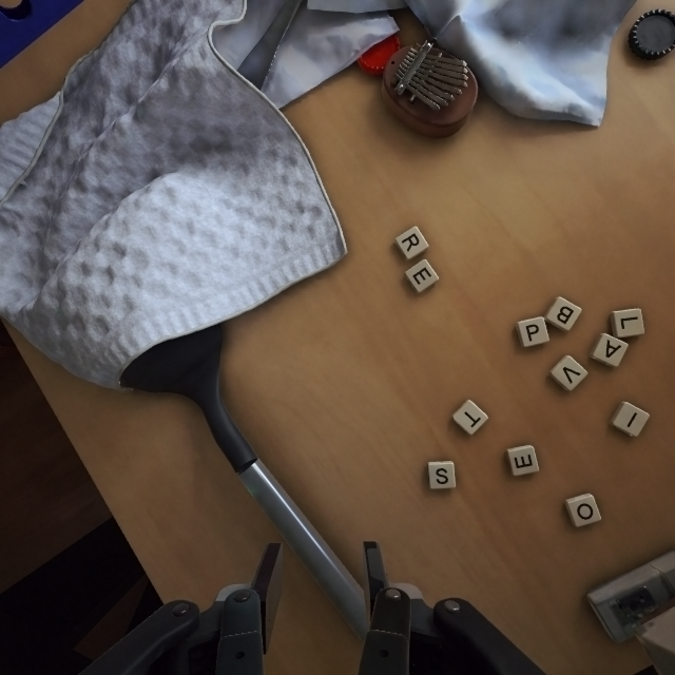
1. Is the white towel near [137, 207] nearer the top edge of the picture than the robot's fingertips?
Yes.
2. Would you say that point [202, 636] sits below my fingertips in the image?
Yes.
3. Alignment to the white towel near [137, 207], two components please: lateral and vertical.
Left: 12.8 cm / up: 19.2 cm.
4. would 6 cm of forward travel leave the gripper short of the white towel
Yes.
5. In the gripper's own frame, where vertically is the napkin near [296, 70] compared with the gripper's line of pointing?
Up: 31.0 cm.
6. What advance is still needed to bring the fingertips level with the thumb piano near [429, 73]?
8.4 cm.
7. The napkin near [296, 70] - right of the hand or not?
No.
